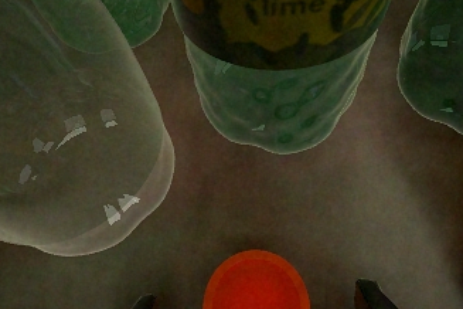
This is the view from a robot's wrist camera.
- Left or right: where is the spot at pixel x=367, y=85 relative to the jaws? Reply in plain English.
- From what I can see, right.
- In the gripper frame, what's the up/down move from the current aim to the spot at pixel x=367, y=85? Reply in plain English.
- Approximately 34 mm up.
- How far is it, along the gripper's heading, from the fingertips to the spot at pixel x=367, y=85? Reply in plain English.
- 82 mm ahead.
